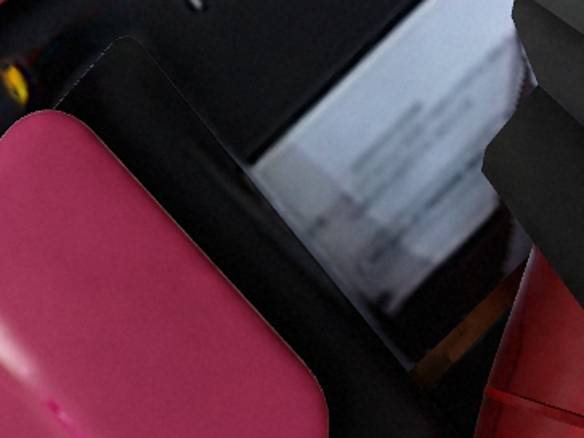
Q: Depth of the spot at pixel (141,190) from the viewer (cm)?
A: ~15.5cm
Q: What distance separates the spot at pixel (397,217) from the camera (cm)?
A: ~17.5cm
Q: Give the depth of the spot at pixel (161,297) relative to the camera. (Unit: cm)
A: ~15.5cm
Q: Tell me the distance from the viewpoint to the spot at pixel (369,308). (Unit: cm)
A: ~17.5cm
